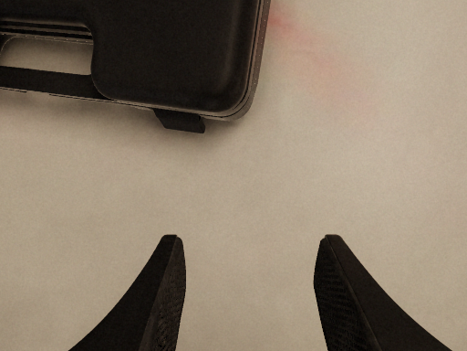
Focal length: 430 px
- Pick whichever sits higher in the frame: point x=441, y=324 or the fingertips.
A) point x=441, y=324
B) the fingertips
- B) the fingertips
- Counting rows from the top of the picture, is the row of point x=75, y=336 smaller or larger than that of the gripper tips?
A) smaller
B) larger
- B) larger
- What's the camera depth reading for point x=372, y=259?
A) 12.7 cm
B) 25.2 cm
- B) 25.2 cm
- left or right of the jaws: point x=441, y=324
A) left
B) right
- B) right
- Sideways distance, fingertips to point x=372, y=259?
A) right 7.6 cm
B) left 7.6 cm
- A) right 7.6 cm
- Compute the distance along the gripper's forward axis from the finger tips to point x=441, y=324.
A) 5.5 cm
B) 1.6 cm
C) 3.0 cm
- A) 5.5 cm
